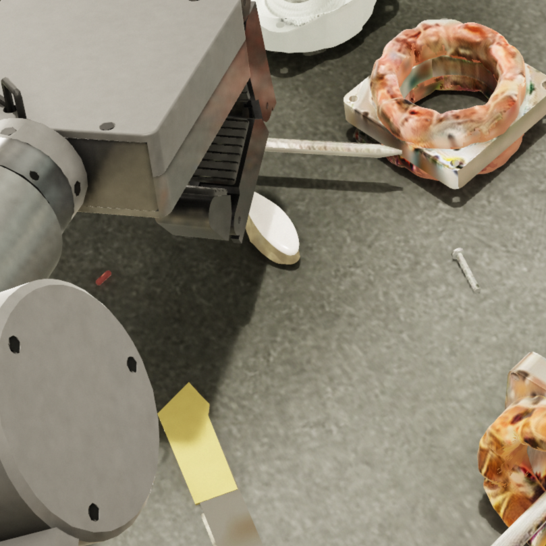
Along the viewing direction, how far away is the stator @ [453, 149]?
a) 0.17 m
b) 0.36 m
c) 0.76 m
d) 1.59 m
c

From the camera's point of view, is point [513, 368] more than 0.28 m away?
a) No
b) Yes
b

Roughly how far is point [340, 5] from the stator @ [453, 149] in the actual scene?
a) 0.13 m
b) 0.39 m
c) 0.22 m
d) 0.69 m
a

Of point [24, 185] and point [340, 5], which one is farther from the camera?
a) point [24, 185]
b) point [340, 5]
b

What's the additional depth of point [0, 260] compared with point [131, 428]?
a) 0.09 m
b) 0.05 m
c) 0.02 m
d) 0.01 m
a

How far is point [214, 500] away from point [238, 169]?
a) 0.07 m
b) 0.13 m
b

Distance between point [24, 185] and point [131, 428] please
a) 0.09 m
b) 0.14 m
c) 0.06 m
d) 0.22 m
b

